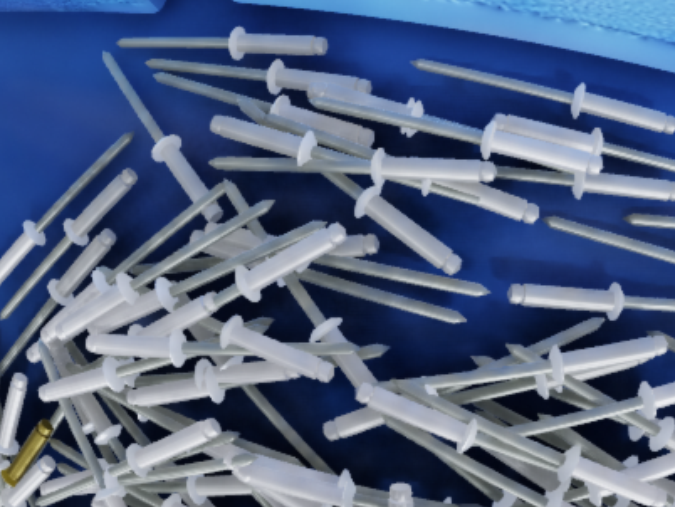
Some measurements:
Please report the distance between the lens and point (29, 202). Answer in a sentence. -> From the viewpoint of this photo, point (29, 202) is 10.5 cm away.
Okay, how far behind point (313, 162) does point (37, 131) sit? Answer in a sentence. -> The distance from the camera to point (37, 131) exceeds that to point (313, 162) by 2.2 cm.
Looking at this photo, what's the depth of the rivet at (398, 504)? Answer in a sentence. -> The image puts the rivet at (398, 504) at a depth of 7.1 cm.
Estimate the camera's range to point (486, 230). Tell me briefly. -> The camera is separated from point (486, 230) by 8.6 cm.
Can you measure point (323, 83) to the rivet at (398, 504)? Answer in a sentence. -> Measured point to point, point (323, 83) and the rivet at (398, 504) are 6.4 cm apart.
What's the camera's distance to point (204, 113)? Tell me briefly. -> Measured from the camera, point (204, 113) is 9.8 cm away.
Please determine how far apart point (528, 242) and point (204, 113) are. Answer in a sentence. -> A straight line from point (528, 242) to point (204, 113) would be 6.2 cm long.
